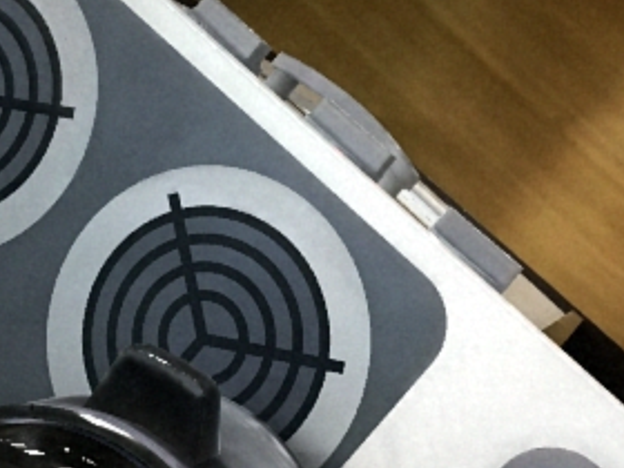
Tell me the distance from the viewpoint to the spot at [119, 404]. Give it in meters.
0.213 m

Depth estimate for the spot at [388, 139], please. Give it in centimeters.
37.4 cm

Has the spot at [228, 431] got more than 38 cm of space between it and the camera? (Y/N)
N

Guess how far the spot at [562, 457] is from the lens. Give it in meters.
0.216 m

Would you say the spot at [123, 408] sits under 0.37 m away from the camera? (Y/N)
Y

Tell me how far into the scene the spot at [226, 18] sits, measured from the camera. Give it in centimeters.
33.6 cm

